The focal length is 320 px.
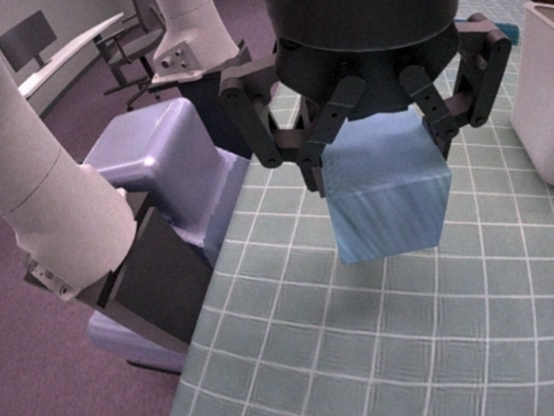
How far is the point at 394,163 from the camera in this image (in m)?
0.164

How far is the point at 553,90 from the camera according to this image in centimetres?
21.2

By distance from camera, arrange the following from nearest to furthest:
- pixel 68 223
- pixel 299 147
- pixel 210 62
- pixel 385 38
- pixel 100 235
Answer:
pixel 385 38 → pixel 299 147 → pixel 68 223 → pixel 100 235 → pixel 210 62

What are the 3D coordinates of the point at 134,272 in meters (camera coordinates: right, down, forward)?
(-0.182, 0.082, 0.374)

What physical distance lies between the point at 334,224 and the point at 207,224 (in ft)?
1.401

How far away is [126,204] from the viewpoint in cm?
40.6

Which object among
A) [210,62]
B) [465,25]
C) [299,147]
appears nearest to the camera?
[465,25]

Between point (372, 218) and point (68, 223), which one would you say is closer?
point (372, 218)

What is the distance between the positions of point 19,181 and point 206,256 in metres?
0.375

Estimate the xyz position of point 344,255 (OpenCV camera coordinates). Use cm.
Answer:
(4.4, 3.1, 20.2)

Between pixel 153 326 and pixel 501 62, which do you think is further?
pixel 153 326

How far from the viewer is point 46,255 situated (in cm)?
29.3

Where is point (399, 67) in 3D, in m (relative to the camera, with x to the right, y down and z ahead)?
(0.049, -0.057, 0.113)

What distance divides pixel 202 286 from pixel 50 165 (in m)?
0.332

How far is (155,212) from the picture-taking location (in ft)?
1.370

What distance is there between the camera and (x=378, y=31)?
80mm

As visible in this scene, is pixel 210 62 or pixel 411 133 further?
pixel 210 62

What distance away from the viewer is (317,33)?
88mm

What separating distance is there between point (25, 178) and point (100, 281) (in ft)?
0.507

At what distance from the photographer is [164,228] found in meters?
0.436

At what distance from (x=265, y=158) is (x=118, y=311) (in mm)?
353

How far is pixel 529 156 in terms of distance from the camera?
290 millimetres

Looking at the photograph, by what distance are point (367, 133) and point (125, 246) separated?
1.027 feet
